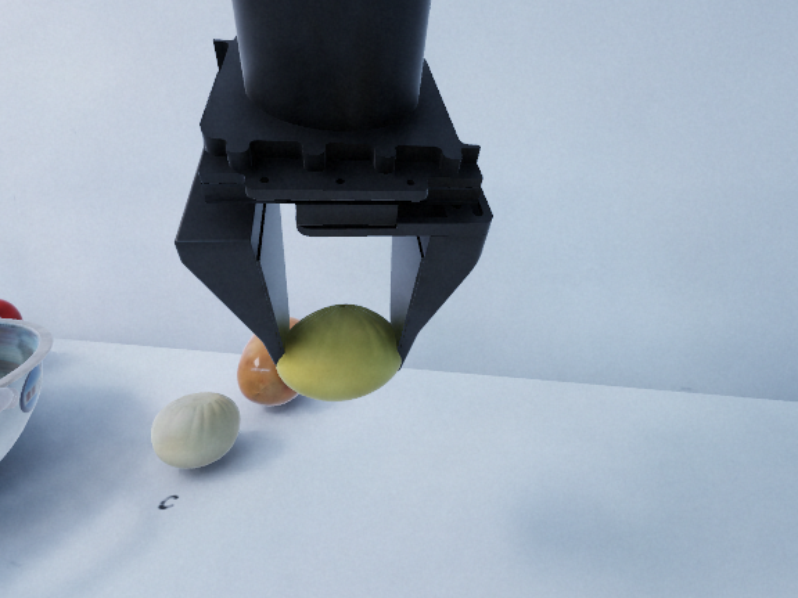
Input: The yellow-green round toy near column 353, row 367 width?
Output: 1.8 in, roughly.
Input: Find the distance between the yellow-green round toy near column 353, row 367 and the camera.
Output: About 6.6 in.
